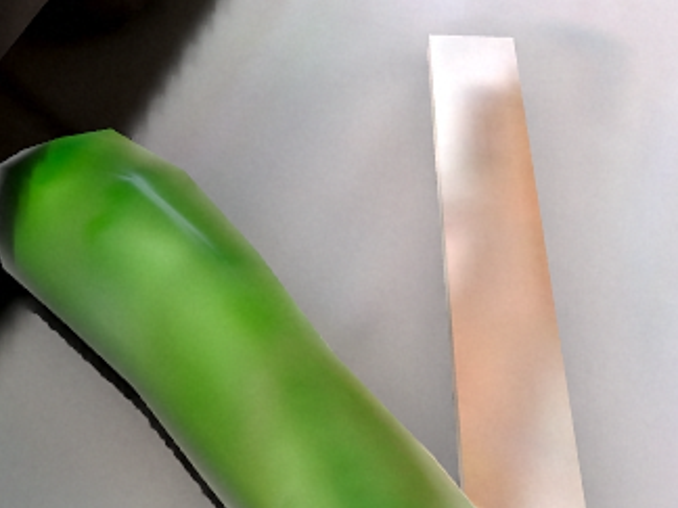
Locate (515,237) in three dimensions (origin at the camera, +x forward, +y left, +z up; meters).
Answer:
(0.162, -0.019, 0.002)

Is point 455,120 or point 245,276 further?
point 455,120

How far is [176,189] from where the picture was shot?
145 mm

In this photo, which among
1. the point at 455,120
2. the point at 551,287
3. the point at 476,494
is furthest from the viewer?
the point at 455,120

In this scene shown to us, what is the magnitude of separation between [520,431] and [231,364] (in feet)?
0.098

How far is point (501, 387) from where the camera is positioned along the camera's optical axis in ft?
0.475

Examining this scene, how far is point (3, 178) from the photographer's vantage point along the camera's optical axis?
0.488 ft

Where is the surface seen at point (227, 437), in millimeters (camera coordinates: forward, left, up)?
(127, 10, -16)

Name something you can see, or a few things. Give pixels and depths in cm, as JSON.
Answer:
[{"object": "cardboard offcut", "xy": [511, 285], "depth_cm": 15.6}]

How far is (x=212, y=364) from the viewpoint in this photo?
129 millimetres

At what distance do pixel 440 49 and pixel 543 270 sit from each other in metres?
0.042

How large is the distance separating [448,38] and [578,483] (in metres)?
0.073

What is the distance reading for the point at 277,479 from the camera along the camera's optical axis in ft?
0.404

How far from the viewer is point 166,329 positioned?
0.133 m

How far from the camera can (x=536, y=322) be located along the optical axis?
15.2 cm

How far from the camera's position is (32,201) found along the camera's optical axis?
0.144m

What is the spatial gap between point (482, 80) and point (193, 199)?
5.3 cm
